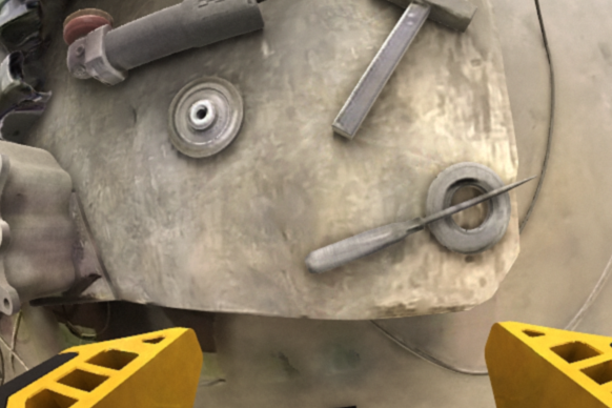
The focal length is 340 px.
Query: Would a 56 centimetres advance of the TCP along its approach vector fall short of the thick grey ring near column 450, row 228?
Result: no
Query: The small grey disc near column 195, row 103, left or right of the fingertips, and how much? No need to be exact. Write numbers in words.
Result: left by sixteen centimetres
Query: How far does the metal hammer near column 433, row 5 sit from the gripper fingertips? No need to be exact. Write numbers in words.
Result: thirty-eight centimetres
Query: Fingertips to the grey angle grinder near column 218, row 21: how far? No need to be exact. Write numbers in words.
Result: thirty-six centimetres
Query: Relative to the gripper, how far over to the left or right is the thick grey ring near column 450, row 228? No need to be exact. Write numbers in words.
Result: right by twelve centimetres
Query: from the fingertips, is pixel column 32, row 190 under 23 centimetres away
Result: no
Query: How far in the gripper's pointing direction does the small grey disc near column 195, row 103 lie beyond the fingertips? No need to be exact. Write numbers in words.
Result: thirty-one centimetres
